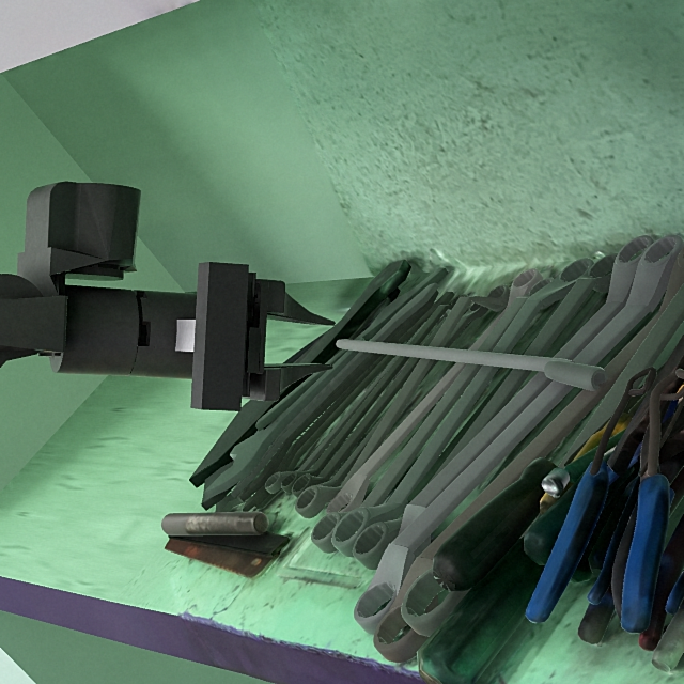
Between the blue-handled pliers at pixel (650, 521) and the point at (293, 418), the distance is 50 centimetres.
The distance from the camera to the long extension bar at pixel (561, 374) comes out to 119 centimetres.
From the lens, the screwdriver at pixel (522, 496) is about 106 centimetres away.
Out of the blue-handled pliers at pixel (650, 521) and the point at (388, 341), closest to the camera is the blue-handled pliers at pixel (650, 521).
Between the point at (442, 613) and the ring spanner at pixel (384, 486), the greater distance from the camera belongs to the ring spanner at pixel (384, 486).
